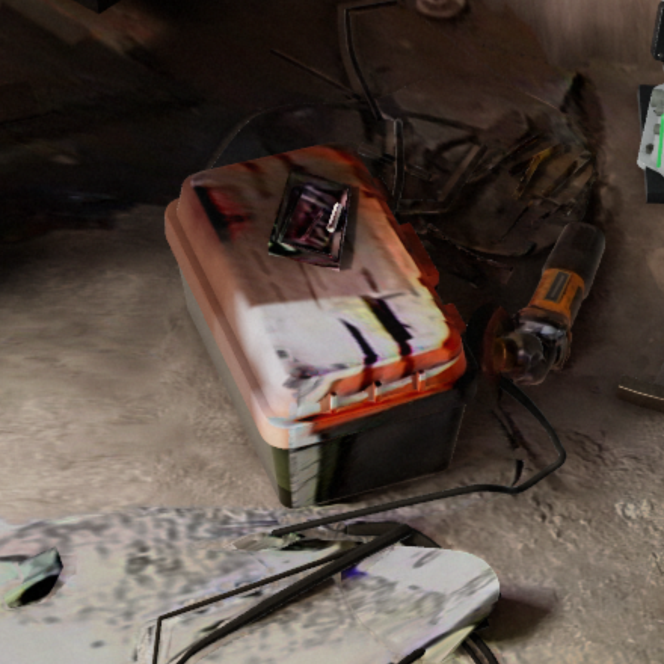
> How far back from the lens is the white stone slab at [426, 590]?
approx. 10.8 ft
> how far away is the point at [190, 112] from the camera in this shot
approx. 12.8 ft
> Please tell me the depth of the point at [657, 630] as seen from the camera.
approx. 10.8 ft
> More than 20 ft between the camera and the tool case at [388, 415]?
no
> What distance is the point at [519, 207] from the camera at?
approx. 12.3 ft
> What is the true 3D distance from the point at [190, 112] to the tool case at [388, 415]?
approx. 2.3 ft
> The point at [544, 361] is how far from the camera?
approx. 11.5 ft
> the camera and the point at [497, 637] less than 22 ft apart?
yes
